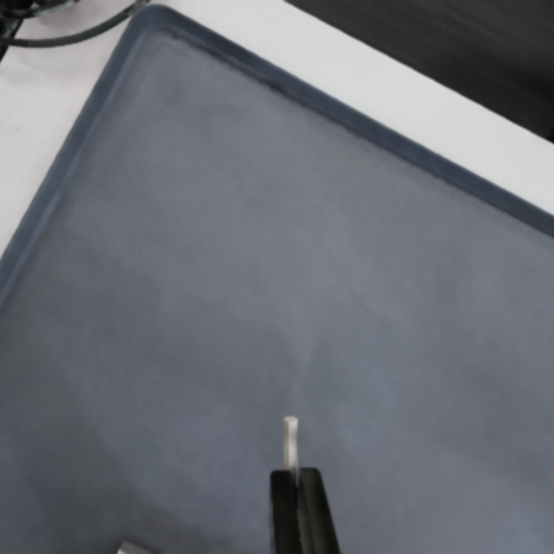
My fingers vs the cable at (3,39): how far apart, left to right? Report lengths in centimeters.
25.9 cm left
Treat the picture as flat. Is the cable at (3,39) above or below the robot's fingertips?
above
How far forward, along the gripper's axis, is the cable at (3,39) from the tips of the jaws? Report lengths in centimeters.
roughly 28.0 cm
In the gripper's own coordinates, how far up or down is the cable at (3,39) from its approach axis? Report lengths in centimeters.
22.7 cm up
